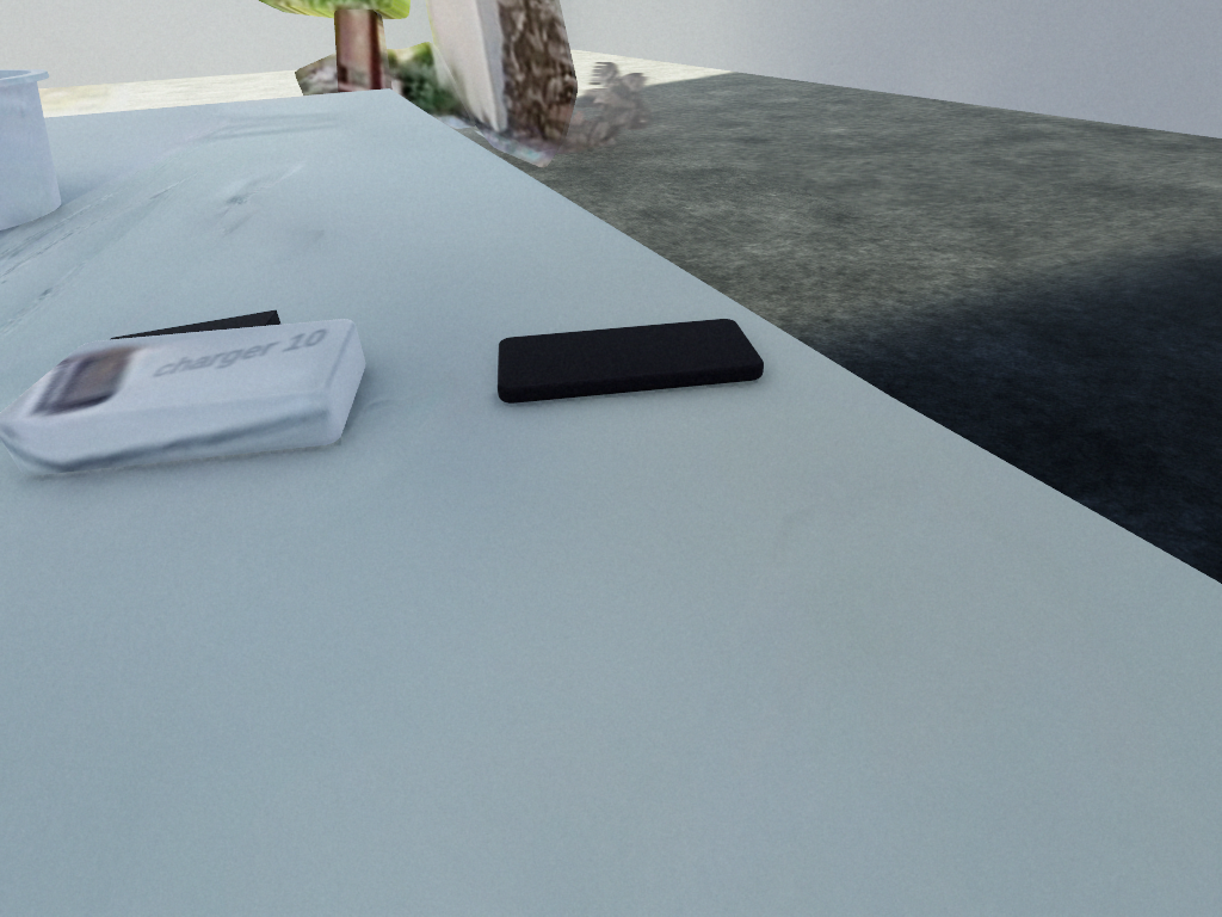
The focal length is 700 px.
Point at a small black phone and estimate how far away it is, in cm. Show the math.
Pixel: (671, 350)
Edge pixels: (497, 371), (753, 347)
Size in pixels = √((753 - 497)² + (371 - 347)²) = 257 px
True size ≈ 13.8 cm
Distance = focal length × true size / size in pixels = 700 × 13.8 / 257 = 37.6 cm
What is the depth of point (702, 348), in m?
0.380
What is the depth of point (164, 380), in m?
0.329
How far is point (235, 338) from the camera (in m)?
0.368
